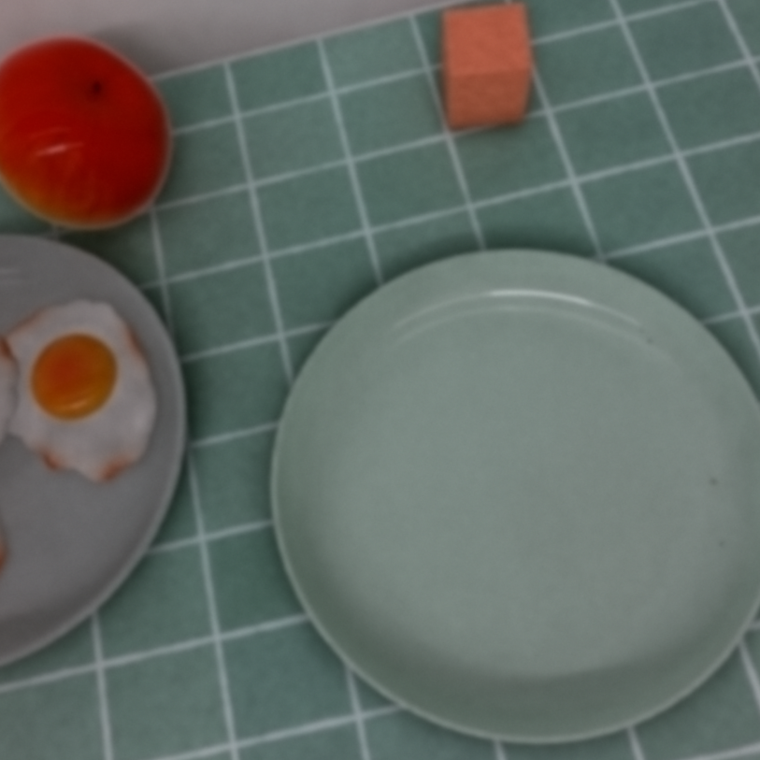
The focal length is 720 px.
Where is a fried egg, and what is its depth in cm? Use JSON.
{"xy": [101, 372], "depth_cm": 29.3}
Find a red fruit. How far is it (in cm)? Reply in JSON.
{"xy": [86, 96], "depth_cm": 27.7}
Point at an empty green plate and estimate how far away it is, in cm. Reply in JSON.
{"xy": [521, 569], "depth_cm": 27.1}
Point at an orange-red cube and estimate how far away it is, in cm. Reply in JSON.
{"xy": [473, 57], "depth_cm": 30.2}
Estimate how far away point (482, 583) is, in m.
0.271
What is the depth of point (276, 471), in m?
0.269
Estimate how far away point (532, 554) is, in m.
0.272
